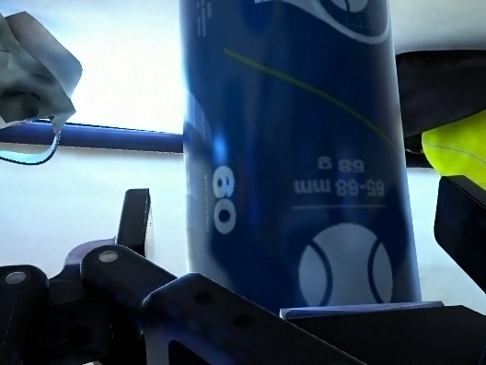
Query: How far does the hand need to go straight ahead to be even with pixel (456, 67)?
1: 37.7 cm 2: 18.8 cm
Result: 2
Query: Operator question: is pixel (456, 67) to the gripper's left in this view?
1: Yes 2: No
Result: 2
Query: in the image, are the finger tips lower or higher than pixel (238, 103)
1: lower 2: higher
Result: 1
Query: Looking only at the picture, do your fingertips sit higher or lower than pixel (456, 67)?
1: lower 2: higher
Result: 1
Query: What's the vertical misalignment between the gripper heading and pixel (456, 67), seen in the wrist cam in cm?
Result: 0.5 cm up
